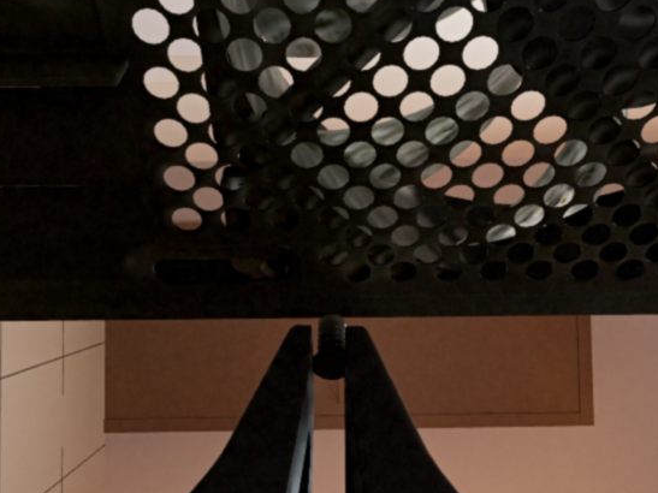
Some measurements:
Based on this photo, what's the distance between the black pc tower @ x=87, y=185 and the spot at x=570, y=117? Use inches. Number only.
Answer: 3
Is the spot at x=63, y=48 more in the foreground than the spot at x=455, y=313?
Answer: yes
Please give distance of the spot at x=63, y=48 from the spot at x=455, y=58. Use inches. Number only.
Answer: 2
